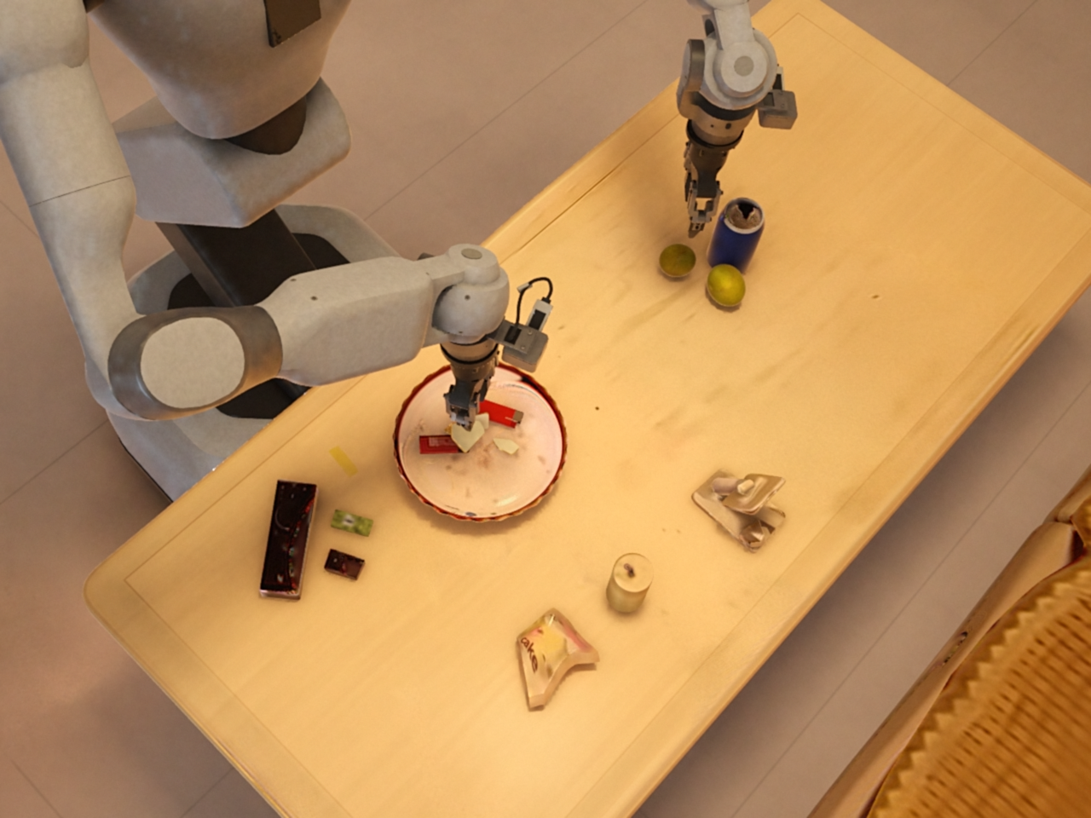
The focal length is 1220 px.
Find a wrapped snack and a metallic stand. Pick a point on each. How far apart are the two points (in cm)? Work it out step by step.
Wrapped snack: pixel (542, 671), depth ~ 146.9 cm
Metallic stand: pixel (750, 509), depth ~ 152.7 cm
Difference in the image plane ~ 32.2 cm
Depth difference = 152.7 - 146.9 = 5.8 cm
Straight-line distance = sqrt(difference in the image plane**2 + depth difference**2) = sqrt(32.2**2 + 5.8**2) = 32.7 cm
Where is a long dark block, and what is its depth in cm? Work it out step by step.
Location: (281, 566)
Edges: (279, 598), (298, 481)
Apparent size = sqrt((298 - 279)**2 + (598 - 481)**2) = 119 px
Physical size ~ 15.4 cm
Depth = focal length * physical size / apparent size = 1220 * 15.4 / 119 = 157.9 cm
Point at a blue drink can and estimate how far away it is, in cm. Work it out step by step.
Location: (741, 233)
Edges: (714, 227), (758, 242)
Apparent size = sqrt((758 - 714)**2 + (242 - 227)**2) = 46 px
Physical size ~ 6.5 cm
Depth = focal length * physical size / apparent size = 1220 * 6.5 / 46 = 172.4 cm
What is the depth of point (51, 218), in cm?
100.3
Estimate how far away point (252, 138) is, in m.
1.322
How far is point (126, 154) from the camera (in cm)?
156.2
